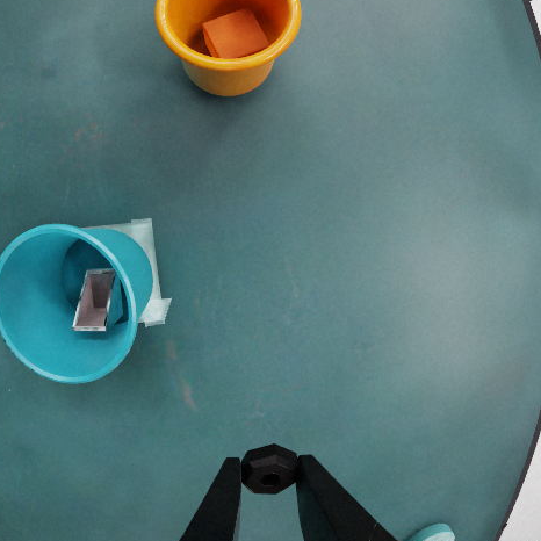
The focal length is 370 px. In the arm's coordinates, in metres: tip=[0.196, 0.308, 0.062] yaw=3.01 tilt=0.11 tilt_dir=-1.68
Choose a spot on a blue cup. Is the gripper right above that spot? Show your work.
Blue cup: pixel (44, 329)
Where the gripper would land: (245, 337)
Error right in the picture: about -0.102 m
Error up in the picture: about 0.018 m
Picture right, in the arm's axes = (cos(yaw), sin(yaw)) = (cos(3.01), sin(3.01)) = (-0.991, 0.131)
Picture up, in the arm's axes = (-sin(yaw), cos(yaw)) = (-0.131, -0.991)
Move = error right * picture right + error up * picture up = -0.102 * (-0.991, 0.131) + 0.018 * (-0.131, -0.991) = (0.099, -0.031) m
Goal = tip + move = (0.196, 0.308) + (0.099, -0.031) = (0.295, 0.277) m
Length of the move = sqrt(0.099^2 + (-0.031)^2) = 0.104 m
Lined up (within 0.02 m)? 0.104 >= 0.02, so no
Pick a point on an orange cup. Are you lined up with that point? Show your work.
Orange cup: pixel (267, 0)
Where the gripper would land: (245, 337)
Error right in the picture: about 0.007 m
Error up in the picture: about 0.175 m
Picture right, in the arm's axes = (cos(yaw), sin(yaw)) = (cos(3.01), sin(3.01)) = (-0.991, 0.131)
Picture up, in the arm's axes = (-sin(yaw), cos(yaw)) = (-0.131, -0.991)
Move = error right * picture right + error up * picture up = 0.007 * (-0.991, 0.131) + 0.175 * (-0.131, -0.991) = (-0.030, -0.173) m
Goal = tip + move = (0.196, 0.308) + (-0.030, -0.173) = (0.166, 0.135) m
Length of the move = sqrt((-0.030)^2 + (-0.173)^2) = 0.176 m
Lined up (within 0.02 m)? 0.176 >= 0.02, so no
